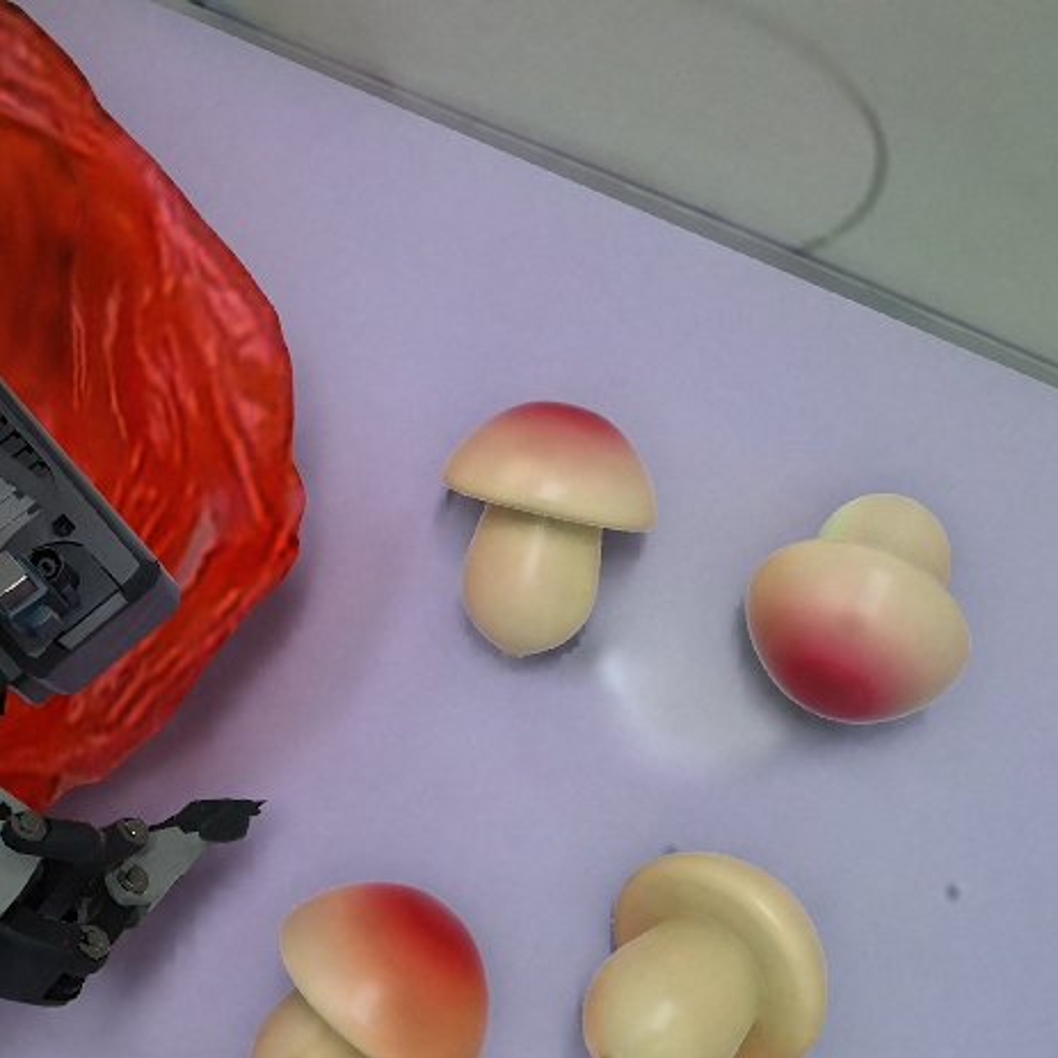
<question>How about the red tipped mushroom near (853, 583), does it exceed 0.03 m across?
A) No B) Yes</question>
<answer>B</answer>
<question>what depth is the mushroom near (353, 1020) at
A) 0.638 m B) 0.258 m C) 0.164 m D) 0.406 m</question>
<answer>D</answer>
